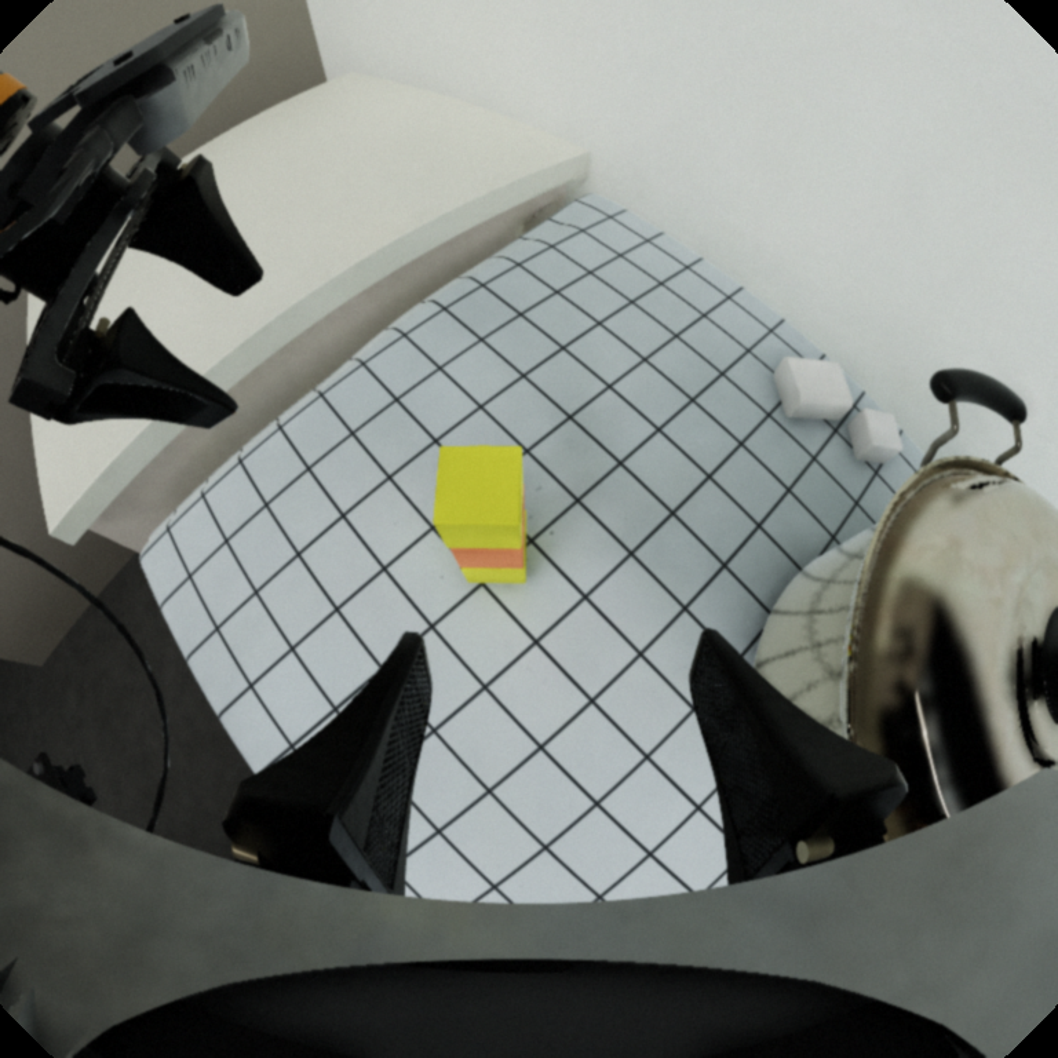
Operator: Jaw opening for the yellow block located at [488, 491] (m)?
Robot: 0.035
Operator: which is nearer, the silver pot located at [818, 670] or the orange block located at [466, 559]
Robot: silver pot
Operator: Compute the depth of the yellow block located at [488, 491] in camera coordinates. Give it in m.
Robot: 0.195
